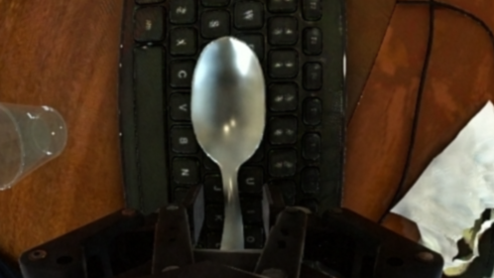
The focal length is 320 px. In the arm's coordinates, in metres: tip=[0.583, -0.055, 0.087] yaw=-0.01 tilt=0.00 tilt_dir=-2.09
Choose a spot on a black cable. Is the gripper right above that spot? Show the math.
Black cable: at (407, 168)
Spot straight below the gripper: (233, 196)
Offset right in the picture ≈ 0.119 m
Offset up in the picture ≈ 0.012 m
Picture right, in the arm's axes = (cos(yaw), sin(yaw)) = (cos(-0.01), sin(-0.01)) = (1.000, -0.010)
Picture up, in the arm's axes = (-sin(yaw), cos(yaw)) = (0.010, 1.000)
Move = offset right × picture right + offset up × picture up = 0.119 × (1.000, -0.010) + 0.012 × (0.010, 1.000) = (0.119, 0.011) m
Target = tip + move = (0.583, -0.055) + (0.119, 0.011) = (0.702, -0.044) m
Length of the move = √(0.119² + 0.011²) = 0.120 m
Lined up (within 0.02 m)? 0.120 ≥ 0.02, so no
